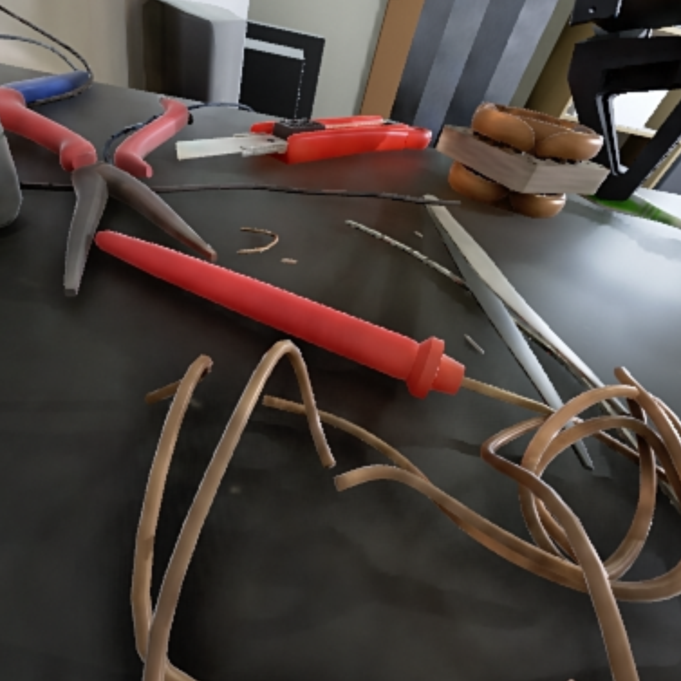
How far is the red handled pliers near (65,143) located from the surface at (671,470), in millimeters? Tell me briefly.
Estimated: 174 mm.
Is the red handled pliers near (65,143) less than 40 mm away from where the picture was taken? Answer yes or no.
no
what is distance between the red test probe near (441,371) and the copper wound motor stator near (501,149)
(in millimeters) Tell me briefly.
158 mm
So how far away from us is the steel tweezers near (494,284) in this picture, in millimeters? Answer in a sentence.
It's about 107 mm away.
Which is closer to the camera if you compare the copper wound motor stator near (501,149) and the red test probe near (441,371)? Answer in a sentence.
The red test probe sits closer.
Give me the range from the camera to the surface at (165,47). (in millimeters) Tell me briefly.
Maybe 608 mm.
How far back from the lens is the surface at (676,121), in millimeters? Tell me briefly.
193 mm.
